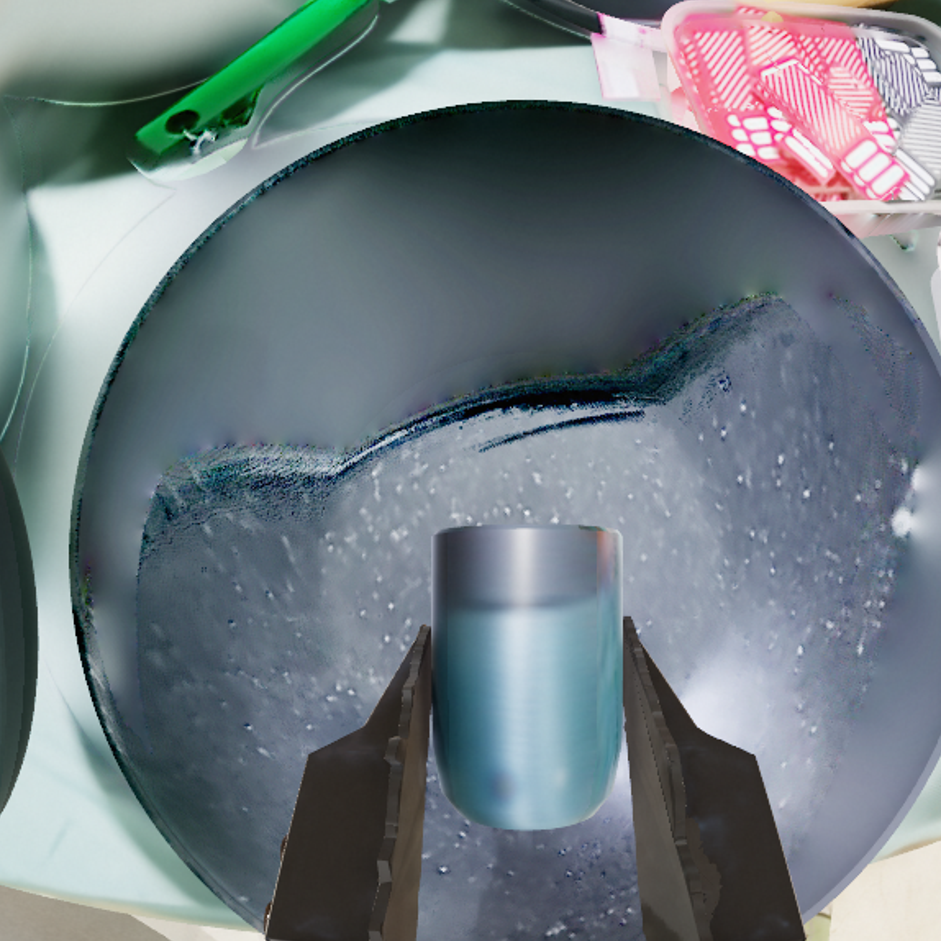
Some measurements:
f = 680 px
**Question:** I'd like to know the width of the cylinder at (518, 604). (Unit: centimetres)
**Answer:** Looks like 2.8 centimeters.

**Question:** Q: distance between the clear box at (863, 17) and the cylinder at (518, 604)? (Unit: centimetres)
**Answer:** My estimate is 38.3 centimeters.

